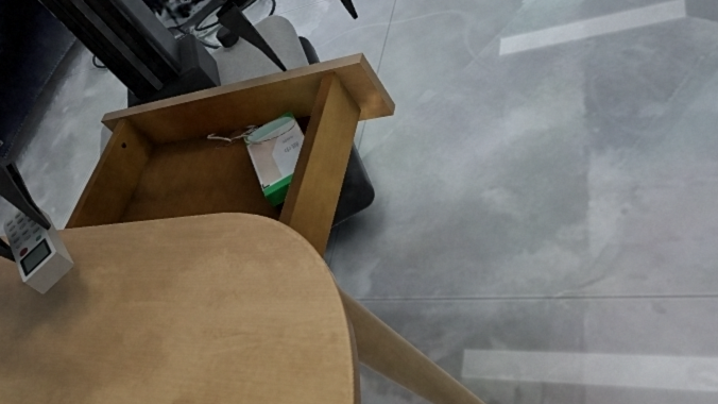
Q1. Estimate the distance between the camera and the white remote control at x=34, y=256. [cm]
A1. 60.5

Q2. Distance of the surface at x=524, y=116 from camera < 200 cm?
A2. Yes.

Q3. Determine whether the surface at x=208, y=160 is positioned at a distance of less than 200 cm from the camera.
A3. Yes.

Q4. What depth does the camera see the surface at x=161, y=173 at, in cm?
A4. 88.3

